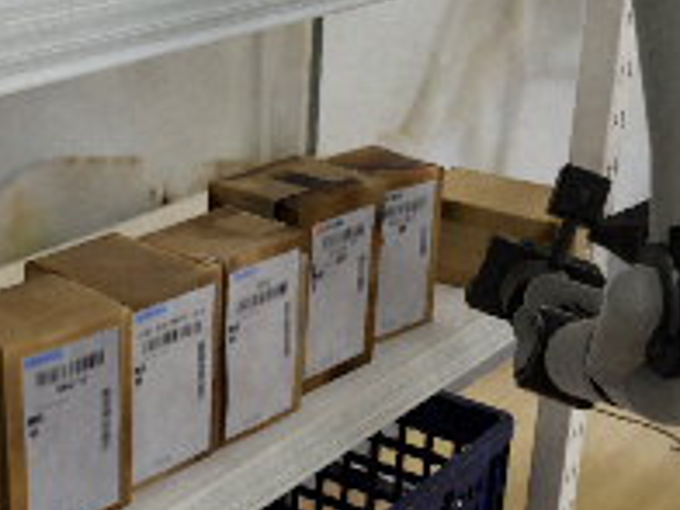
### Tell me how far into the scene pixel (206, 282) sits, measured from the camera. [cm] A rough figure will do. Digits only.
98

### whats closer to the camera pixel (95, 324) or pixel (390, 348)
pixel (95, 324)

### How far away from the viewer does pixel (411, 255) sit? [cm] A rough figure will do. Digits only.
123

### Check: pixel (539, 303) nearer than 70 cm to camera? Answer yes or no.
No

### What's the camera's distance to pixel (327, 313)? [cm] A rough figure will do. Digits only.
113

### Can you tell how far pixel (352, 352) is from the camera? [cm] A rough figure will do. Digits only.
118

